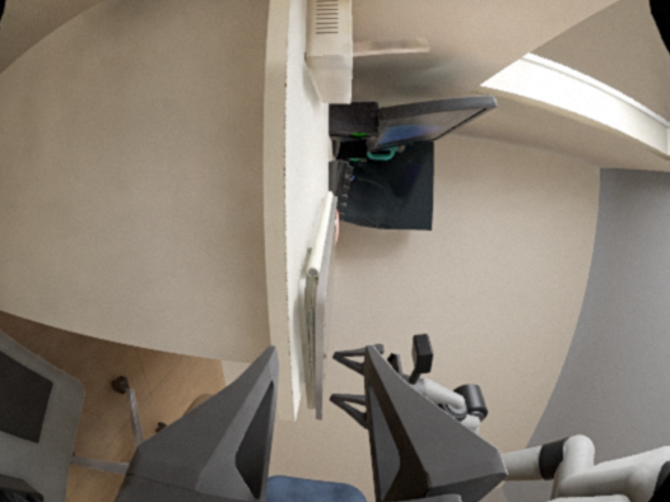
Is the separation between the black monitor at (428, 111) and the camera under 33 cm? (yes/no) No
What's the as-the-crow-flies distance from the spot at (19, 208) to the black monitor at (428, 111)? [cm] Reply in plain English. The Euclidean distance from the spot at (19, 208) to the black monitor at (428, 111) measures 70.8 cm.
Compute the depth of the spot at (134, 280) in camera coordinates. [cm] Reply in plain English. From the lens, the spot at (134, 280) is about 24.3 cm away.
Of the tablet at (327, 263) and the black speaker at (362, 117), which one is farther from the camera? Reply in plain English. Measured from the camera, the farther of the black speaker at (362, 117) and the tablet at (327, 263) is the black speaker.
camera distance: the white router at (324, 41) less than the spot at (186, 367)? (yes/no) Yes
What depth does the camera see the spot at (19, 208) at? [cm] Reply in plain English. The spot at (19, 208) is at a depth of 23.1 cm.
